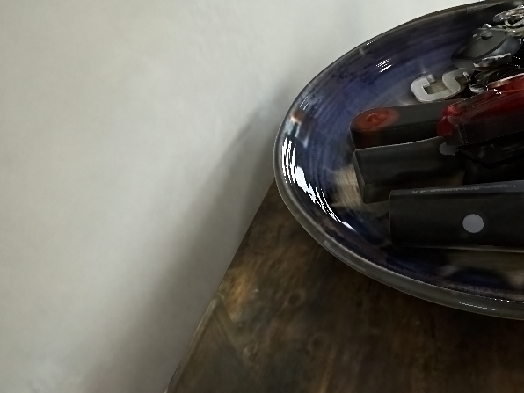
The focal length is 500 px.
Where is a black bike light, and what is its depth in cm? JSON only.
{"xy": [486, 207], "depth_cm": 23.1}
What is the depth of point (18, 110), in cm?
18.6
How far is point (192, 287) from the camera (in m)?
0.279
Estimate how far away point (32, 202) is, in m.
0.190
